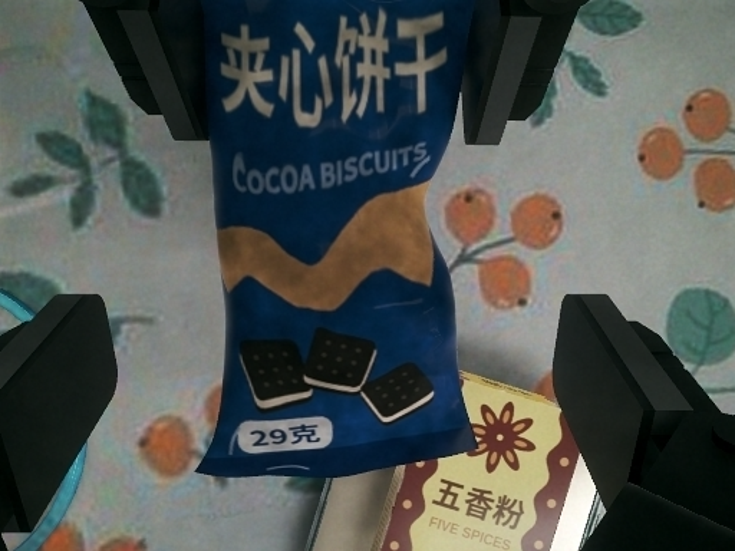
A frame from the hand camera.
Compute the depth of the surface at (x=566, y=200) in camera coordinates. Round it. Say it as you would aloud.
Twenty-six centimetres
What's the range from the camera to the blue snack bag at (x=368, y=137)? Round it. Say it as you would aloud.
Thirteen centimetres
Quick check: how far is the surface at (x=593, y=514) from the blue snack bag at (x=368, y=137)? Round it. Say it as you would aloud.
Twenty centimetres
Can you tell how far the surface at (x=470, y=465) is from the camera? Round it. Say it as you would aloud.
Twenty-two centimetres
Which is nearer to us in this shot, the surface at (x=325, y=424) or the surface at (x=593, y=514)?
The surface at (x=325, y=424)
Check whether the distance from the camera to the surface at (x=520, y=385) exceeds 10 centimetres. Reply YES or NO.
YES
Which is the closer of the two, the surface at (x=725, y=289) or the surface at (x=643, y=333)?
The surface at (x=643, y=333)
